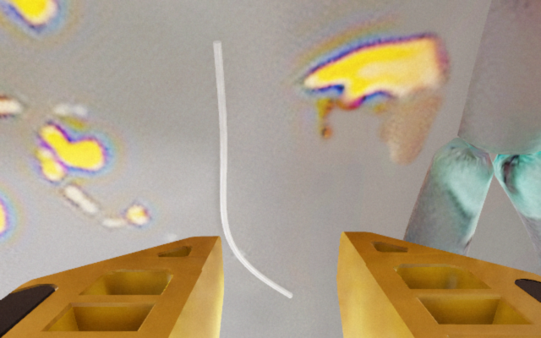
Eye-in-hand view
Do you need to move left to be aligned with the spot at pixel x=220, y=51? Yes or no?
Yes
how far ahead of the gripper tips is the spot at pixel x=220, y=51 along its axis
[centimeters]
2.3
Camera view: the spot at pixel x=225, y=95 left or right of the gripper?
left
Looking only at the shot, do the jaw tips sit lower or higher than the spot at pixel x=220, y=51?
Lower
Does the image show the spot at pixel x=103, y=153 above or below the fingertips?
Above
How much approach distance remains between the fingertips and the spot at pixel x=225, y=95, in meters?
0.026
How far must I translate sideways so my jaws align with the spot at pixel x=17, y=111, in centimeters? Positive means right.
-5.8
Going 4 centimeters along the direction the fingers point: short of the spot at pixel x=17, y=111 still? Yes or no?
No
